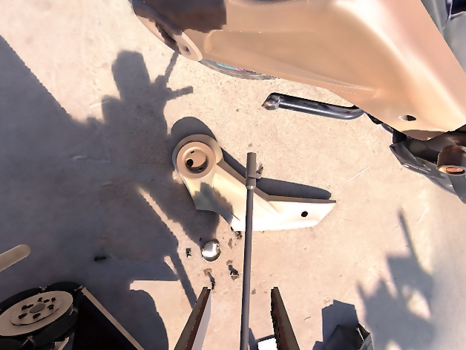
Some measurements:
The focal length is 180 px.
The gripper-frame move from the fingertips to the scooter kickstand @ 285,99 is 65 mm to the right, 217 mm up and 117 mm forward.
Seen from the wrist camera, the small round cap @ 210,249 is offset from the fingertips by 85 mm to the left.
Depth aside, aligning with the point at 147,128 needs a move of 223 mm to the left and 209 mm up.
The point at 210,262 sits 359 mm from the gripper's fingertips.
The gap from the gripper tips to the point at 167,247 is around 361 mm.
The distance from the camera to the small round cap @ 210,249 is 452 mm.
